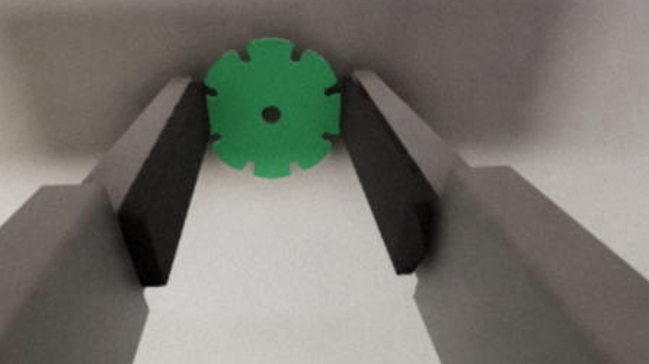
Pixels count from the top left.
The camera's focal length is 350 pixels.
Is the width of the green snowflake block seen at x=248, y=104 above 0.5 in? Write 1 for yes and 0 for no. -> 1
